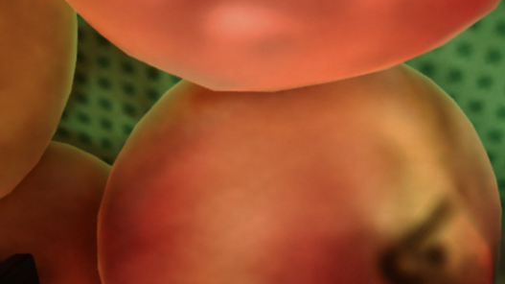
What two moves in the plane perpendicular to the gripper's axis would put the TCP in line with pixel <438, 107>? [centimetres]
right: 2.6; up: 3.0
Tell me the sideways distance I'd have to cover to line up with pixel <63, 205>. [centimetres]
left: 4.7
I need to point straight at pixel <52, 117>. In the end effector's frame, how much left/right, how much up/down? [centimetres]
left: 3.9; up: 2.8
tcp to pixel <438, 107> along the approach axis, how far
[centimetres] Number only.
0.7
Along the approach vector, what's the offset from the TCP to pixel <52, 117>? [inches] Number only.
0.4
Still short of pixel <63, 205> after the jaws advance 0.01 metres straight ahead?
yes
